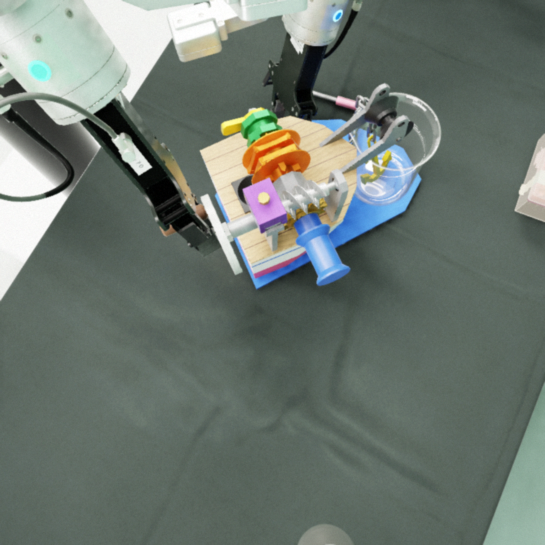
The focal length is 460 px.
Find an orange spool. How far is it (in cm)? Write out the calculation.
Pixel: (277, 154)
Edge pixels: (244, 166), (300, 148)
Span in pixels = sqrt((300 - 244)^2 + (166 - 148)^2) = 59 px
Real span ≈ 5.7 cm
Depth = focal length * real span / span in pixels = 460 * 5.7 / 59 = 44.4 cm
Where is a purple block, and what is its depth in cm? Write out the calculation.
Pixel: (267, 215)
Edge pixels: (255, 183), (274, 224)
Span in pixels = sqrt((274 - 255)^2 + (224 - 183)^2) = 45 px
Real span ≈ 3.6 cm
Depth = focal length * real span / span in pixels = 460 * 3.6 / 45 = 36.8 cm
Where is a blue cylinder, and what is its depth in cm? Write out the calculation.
Pixel: (322, 244)
Edge pixels: (303, 216), (335, 280)
Span in pixels = sqrt((335 - 303)^2 + (280 - 216)^2) = 72 px
Real span ≈ 6.4 cm
Depth = focal length * real span / span in pixels = 460 * 6.4 / 72 = 40.9 cm
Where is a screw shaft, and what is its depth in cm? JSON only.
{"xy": [305, 193], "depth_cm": 38.2}
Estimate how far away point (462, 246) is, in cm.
58.1
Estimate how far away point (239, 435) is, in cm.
53.8
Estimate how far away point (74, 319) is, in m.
0.583
